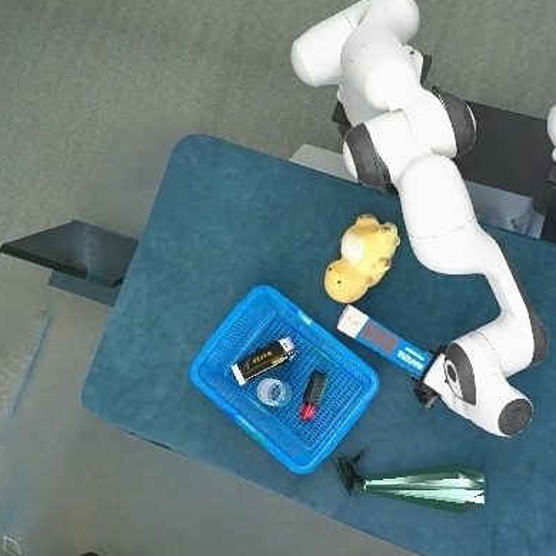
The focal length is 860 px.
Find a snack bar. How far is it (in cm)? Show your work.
Pixel: (269, 362)
Edge pixels: (235, 376), (294, 344)
Apparent span = sqrt((294 - 235)^2 + (376 - 344)^2) = 67 px
Actual span ≈ 14.6 cm
Distance from the camera = focal length * actual span / apparent span = 860 * 14.6 / 67 = 187.4 cm
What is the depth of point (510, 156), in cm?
254.3
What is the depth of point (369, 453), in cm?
182.3
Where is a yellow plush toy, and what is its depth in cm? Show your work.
Pixel: (352, 278)
Edge pixels: (342, 302), (379, 224)
Apparent span = sqrt((379 - 342)^2 + (302 - 224)^2) = 86 px
Actual span ≈ 18.7 cm
Distance from the camera = focal length * actual span / apparent span = 860 * 18.7 / 86 = 187.0 cm
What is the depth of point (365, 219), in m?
1.85
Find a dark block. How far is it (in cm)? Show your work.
Pixel: (312, 403)
Edge pixels: (304, 419), (321, 373)
Apparent span = sqrt((321 - 304)^2 + (419 - 373)^2) = 49 px
Actual span ≈ 10.6 cm
Distance from the camera = focal length * actual span / apparent span = 860 * 10.6 / 49 = 186.0 cm
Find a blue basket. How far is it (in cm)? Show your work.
Pixel: (207, 372)
Edge pixels: (220, 326), (345, 431)
Apparent span = sqrt((345 - 220)^2 + (431 - 326)^2) = 163 px
Actual span ≈ 34.7 cm
Distance from the camera = focal length * actual span / apparent span = 860 * 34.7 / 163 = 183.1 cm
